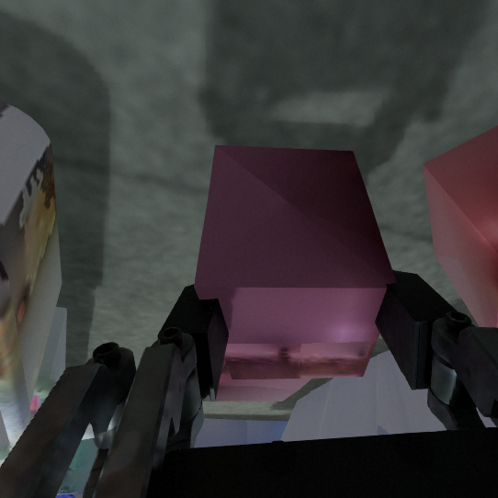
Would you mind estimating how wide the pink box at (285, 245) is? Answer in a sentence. It's about 2.4 inches across.
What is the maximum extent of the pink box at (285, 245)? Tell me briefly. close to 4.0 inches
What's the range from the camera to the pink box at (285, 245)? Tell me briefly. 4.0 inches or so.
